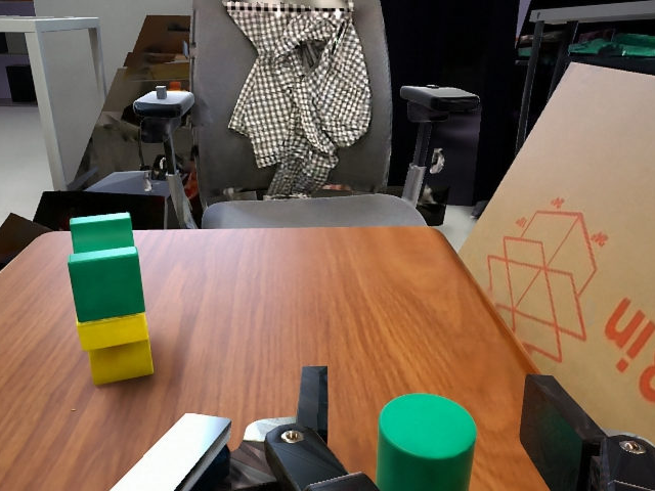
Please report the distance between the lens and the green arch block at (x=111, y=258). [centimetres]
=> It's 24.9cm away.
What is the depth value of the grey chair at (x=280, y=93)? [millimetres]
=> The camera is 1336mm from the grey chair at (x=280, y=93).
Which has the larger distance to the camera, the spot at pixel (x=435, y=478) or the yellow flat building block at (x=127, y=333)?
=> The yellow flat building block at (x=127, y=333) is deeper.
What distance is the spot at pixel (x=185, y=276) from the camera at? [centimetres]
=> Around 40.3cm.
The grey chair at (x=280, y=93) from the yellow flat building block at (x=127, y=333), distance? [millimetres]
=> Roughly 1144mm in a straight line.
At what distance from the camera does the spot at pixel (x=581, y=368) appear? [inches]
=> 13.1in.
